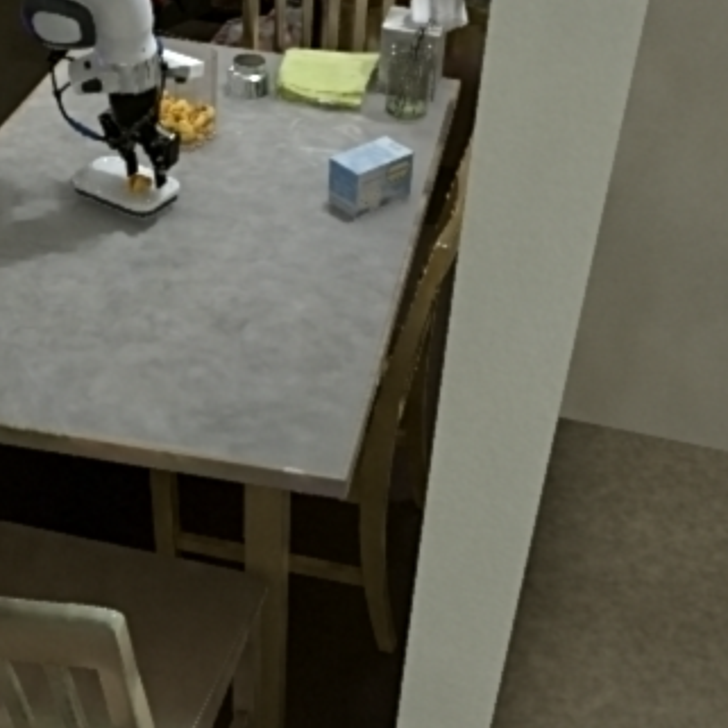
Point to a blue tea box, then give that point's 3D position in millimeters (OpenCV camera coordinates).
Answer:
[375,187], at (20, -286, 1997)

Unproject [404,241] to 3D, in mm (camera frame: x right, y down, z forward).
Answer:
(67, -194, 1954)

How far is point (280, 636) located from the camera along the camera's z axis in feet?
6.097

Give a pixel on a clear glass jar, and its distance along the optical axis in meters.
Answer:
(402,107), 2.255 meters

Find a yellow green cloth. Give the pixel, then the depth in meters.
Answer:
(318,80), 2.347 meters

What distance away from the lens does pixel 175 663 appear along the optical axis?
5.351 feet

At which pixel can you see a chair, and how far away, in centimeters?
(60, 695), 127.0 centimeters

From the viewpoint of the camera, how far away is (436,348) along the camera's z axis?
300.8cm

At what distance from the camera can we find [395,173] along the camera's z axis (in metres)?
2.017

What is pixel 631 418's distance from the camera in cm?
277.3

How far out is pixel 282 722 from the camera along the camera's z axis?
2.045m

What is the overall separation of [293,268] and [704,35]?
0.936m

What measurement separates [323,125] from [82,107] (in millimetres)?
433

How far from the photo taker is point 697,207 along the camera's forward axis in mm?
2433

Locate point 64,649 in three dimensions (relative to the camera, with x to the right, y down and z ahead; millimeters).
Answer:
(-293, 281, 1172)

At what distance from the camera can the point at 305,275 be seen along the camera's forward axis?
73.13 inches

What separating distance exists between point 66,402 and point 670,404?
157.5 centimetres
